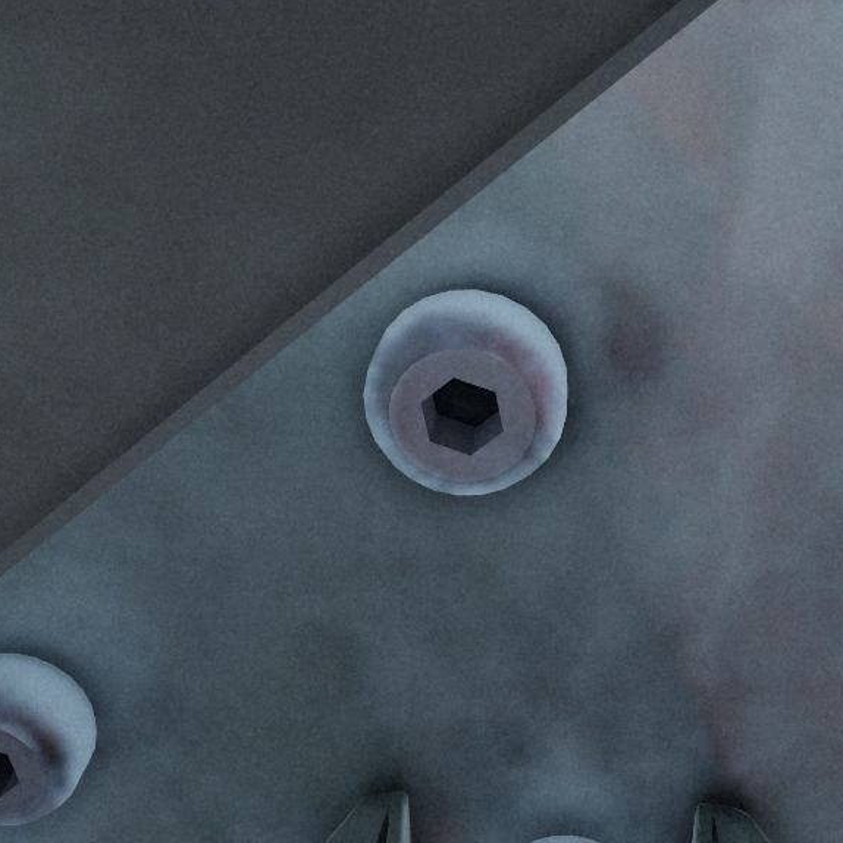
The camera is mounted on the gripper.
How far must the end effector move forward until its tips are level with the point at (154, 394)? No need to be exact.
4 cm

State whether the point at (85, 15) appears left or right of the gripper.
Left

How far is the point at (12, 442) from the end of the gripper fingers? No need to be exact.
7 cm

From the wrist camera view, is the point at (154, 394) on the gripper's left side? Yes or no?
Yes

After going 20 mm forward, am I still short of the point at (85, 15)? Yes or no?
Yes

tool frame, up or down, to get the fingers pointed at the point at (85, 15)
Up

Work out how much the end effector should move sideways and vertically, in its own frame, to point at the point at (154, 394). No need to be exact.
Left by 4 cm and up by 2 cm

